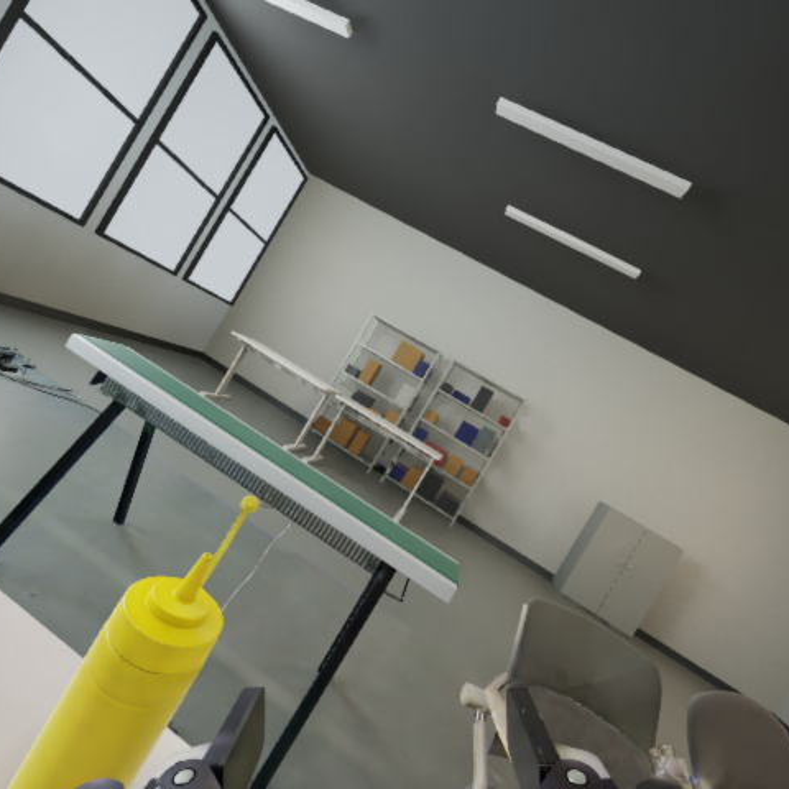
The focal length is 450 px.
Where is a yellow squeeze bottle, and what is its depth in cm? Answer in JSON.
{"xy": [79, 743], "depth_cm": 24.0}
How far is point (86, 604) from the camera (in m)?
1.419
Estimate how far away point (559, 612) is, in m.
1.070
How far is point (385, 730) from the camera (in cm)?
163.1
